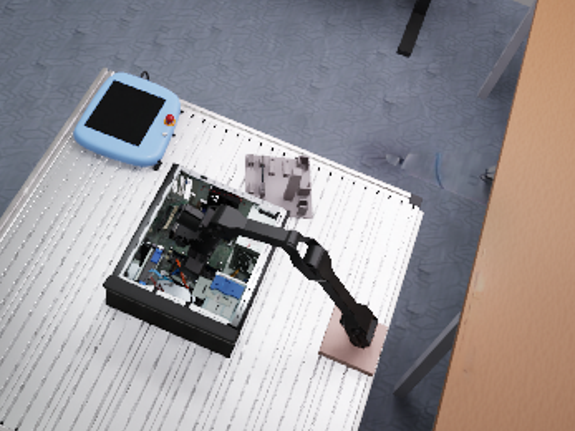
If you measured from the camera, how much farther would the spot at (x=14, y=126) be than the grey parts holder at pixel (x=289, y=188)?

around 0.91 meters

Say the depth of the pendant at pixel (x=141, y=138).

around 2.49 meters

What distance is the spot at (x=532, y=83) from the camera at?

around 3.06 meters

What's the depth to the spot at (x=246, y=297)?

around 2.14 meters

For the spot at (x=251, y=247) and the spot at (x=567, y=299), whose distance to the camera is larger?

the spot at (x=567, y=299)

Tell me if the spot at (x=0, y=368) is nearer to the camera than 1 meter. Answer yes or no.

no

